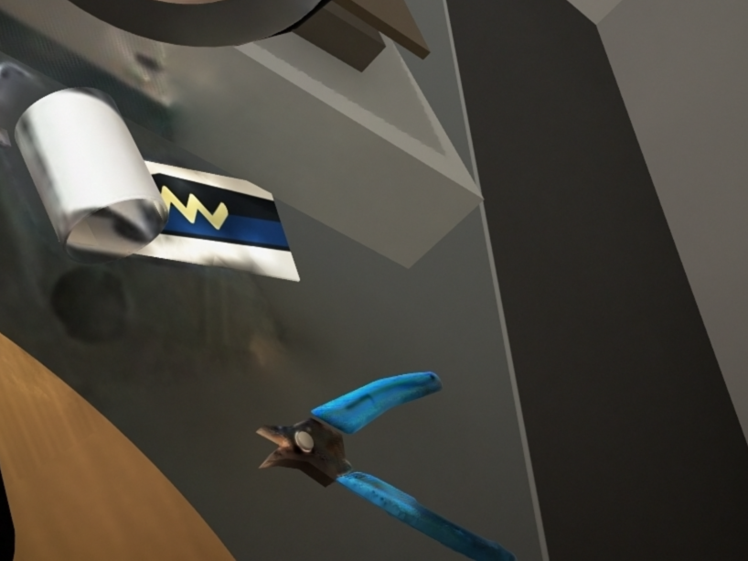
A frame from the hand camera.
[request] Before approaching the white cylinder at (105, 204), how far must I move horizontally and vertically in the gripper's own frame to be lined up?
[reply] Left: 8.8 centimeters and down: 8.6 centimeters.
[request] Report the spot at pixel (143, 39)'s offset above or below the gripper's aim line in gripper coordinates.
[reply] Down: 6.2 centimeters.
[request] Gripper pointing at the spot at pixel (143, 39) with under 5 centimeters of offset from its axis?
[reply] No.
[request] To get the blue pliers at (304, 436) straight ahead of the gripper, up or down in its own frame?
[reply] Down.
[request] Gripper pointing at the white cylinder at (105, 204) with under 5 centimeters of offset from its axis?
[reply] No.
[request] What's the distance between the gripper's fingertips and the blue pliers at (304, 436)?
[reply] ~27.7 centimeters.
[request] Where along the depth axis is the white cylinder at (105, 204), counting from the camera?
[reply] ~35.5 centimeters.
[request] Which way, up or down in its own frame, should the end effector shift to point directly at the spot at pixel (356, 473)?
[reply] Down.
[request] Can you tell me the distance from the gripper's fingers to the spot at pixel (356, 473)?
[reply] ~28.6 centimeters.
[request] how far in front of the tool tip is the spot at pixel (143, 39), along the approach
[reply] ~32.6 centimeters.
